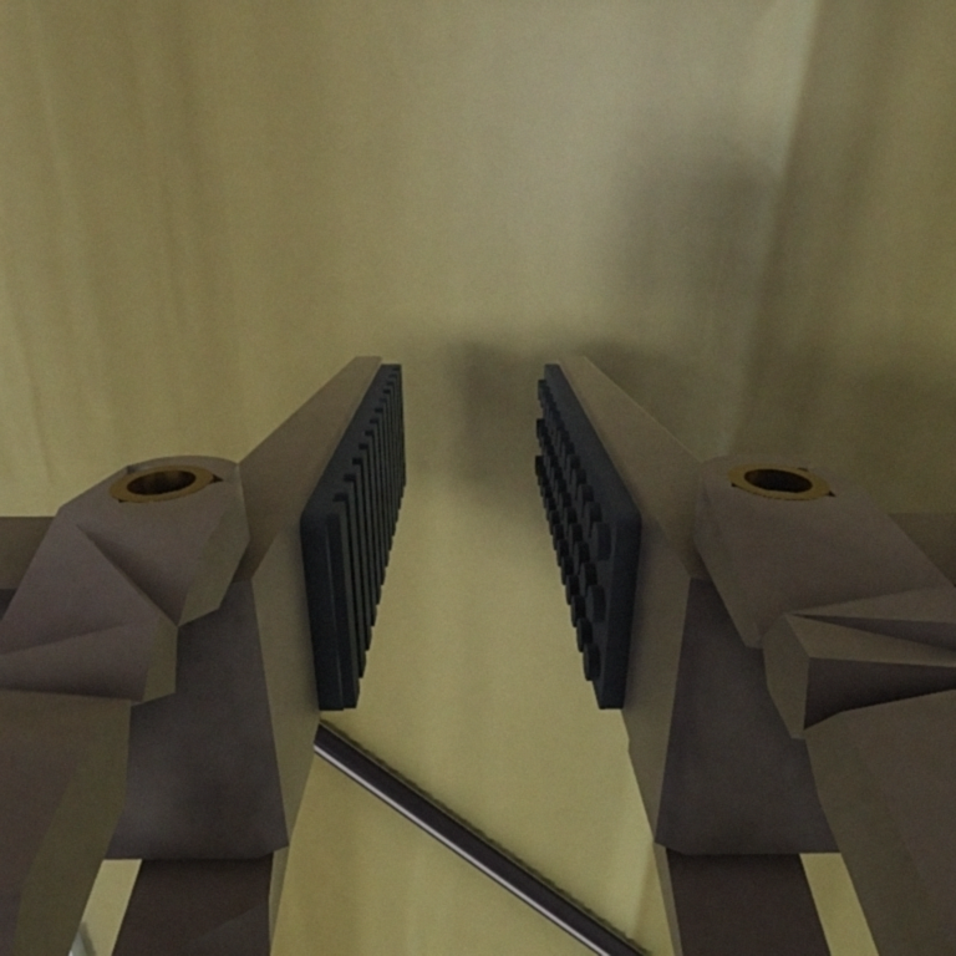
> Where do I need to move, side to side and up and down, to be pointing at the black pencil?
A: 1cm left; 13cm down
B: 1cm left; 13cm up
A
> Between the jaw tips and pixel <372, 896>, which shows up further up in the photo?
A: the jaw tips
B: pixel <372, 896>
A
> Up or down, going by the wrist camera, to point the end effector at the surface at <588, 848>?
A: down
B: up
A
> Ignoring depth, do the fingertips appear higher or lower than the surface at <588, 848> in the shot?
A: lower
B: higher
B
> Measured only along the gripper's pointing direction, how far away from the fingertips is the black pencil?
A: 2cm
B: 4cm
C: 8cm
B
